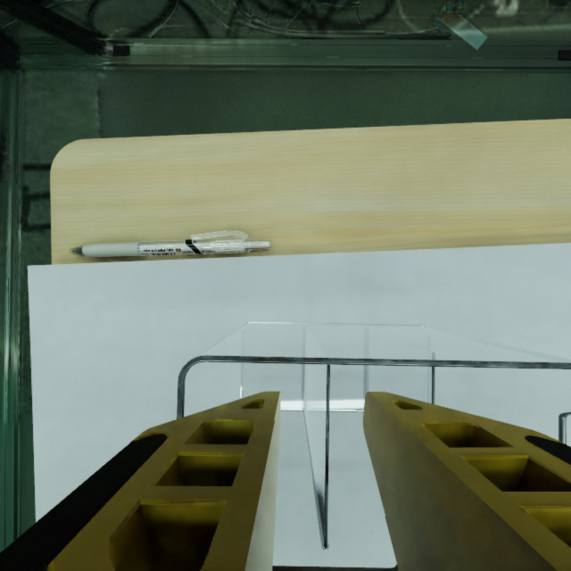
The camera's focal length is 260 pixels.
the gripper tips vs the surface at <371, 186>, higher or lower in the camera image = lower
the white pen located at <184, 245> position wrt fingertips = left 8 cm, up 3 cm, forward 12 cm
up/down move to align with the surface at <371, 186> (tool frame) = up 7 cm
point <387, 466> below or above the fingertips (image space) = below
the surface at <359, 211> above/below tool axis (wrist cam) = up 5 cm
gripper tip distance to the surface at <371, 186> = 17 cm
